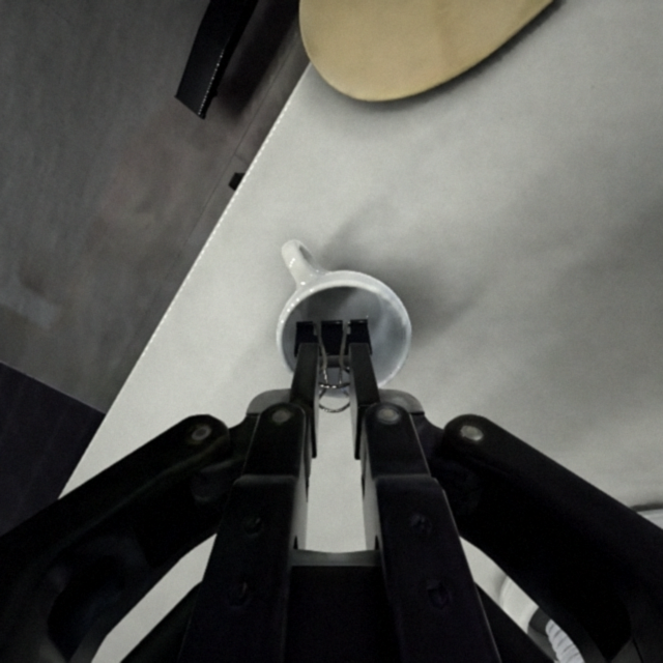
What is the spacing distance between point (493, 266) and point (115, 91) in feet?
3.679

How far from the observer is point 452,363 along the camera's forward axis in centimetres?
20.5

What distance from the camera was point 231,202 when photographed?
16.4 cm

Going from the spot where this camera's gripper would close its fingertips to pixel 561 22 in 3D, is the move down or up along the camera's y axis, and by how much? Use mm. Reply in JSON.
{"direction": "up", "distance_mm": 141}

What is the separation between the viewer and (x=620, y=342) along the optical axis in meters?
0.195

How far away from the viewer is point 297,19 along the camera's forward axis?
30.28 inches

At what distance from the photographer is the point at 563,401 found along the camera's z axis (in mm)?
216

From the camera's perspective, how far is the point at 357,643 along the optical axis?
0.137ft

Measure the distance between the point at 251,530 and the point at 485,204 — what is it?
0.174 metres

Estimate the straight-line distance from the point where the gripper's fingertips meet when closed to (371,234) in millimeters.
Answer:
83

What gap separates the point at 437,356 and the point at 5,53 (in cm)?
131.7

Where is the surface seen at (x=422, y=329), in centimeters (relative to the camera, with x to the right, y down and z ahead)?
(5.6, -0.1, 19.5)

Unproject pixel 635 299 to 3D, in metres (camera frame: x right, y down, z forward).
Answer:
(0.176, -0.018, 0.183)

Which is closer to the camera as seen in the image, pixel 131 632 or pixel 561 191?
pixel 561 191

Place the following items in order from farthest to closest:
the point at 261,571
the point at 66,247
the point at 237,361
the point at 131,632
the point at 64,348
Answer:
1. the point at 64,348
2. the point at 66,247
3. the point at 131,632
4. the point at 237,361
5. the point at 261,571

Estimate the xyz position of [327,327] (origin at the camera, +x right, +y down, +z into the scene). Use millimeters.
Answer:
(-2, -2, 142)

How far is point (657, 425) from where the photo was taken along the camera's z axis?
0.223m

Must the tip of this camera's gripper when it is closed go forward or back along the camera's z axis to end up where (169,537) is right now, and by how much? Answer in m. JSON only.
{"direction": "back", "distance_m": 0.050}

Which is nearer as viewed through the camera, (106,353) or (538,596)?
(538,596)

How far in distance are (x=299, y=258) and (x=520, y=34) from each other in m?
0.132

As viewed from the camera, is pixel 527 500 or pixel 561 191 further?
pixel 561 191

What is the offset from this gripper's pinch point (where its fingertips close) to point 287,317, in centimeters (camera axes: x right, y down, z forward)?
(-2.0, -1.9, 1.5)

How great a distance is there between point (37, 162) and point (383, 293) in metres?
1.278

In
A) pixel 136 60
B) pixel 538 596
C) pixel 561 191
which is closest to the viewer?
pixel 538 596

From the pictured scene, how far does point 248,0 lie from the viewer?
2.101ft

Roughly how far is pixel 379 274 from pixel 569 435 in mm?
189

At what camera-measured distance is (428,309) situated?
0.188m
